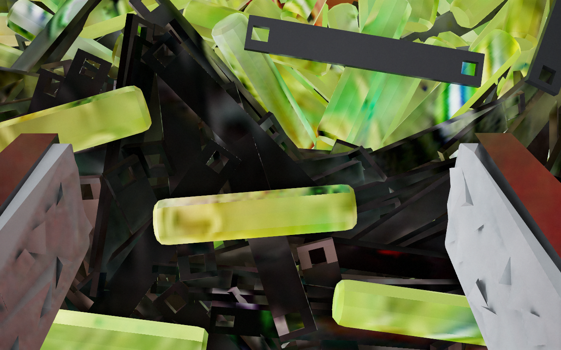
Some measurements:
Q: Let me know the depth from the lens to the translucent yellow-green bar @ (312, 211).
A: 112mm.
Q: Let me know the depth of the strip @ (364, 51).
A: 134mm.
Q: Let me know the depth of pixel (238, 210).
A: 113mm.
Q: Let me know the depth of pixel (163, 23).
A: 138mm.
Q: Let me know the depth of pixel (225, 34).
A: 133mm.
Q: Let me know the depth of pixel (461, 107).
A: 139mm.
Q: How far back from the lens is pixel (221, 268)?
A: 124mm.
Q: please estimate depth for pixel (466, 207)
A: 68mm.
